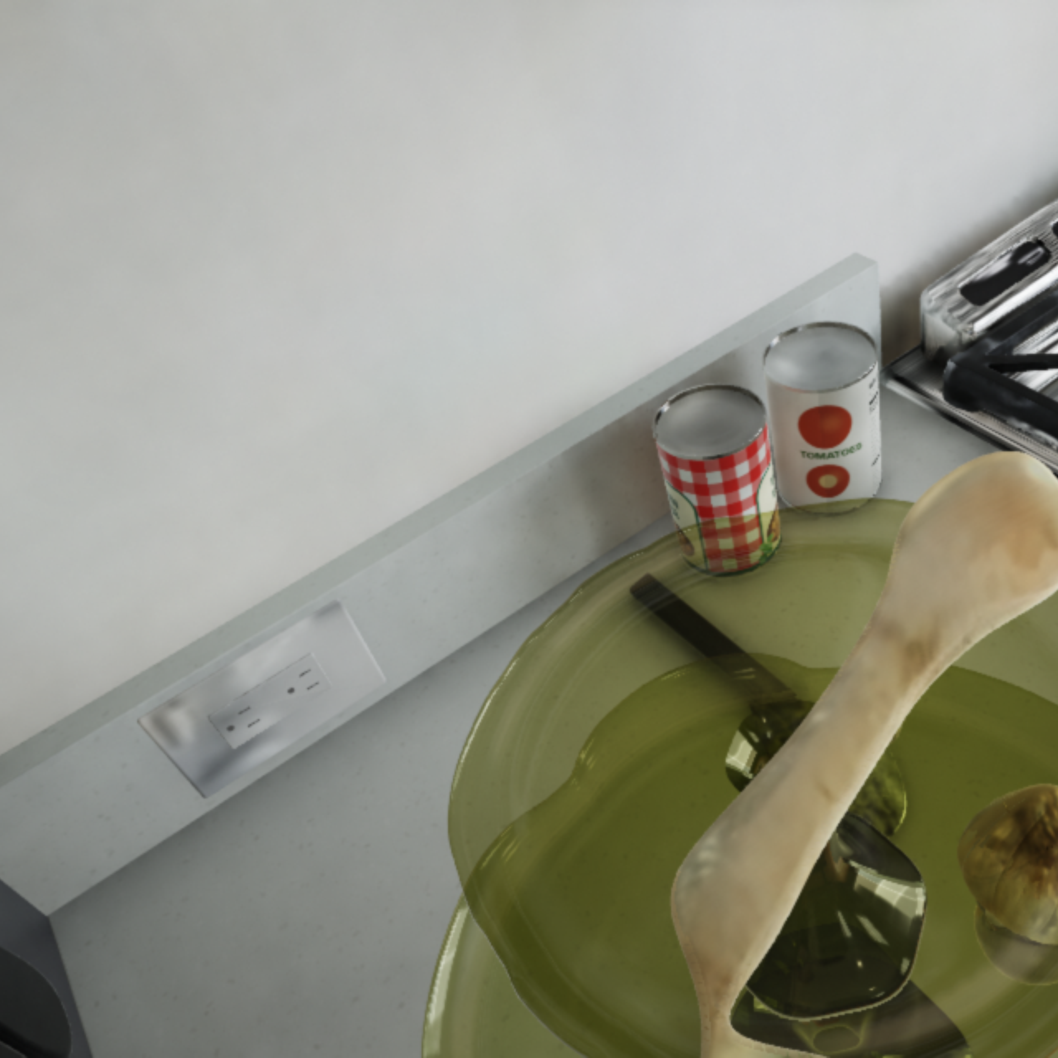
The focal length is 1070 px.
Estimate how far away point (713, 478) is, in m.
0.651
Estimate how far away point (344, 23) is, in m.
0.496
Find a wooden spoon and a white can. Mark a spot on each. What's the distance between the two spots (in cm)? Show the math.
Wooden spoon: pixel (769, 845), depth ≈ 31.1 cm
White can: pixel (829, 366), depth ≈ 68.4 cm
Offset across the image ≈ 21.0 cm
Depth offset = 68.4 − 31.1 = 37.3 cm
Straight-line distance = √(offset across the image² + depth offset²) = √(21.0² + 37.3²) = 42.8 cm
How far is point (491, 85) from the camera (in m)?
0.554
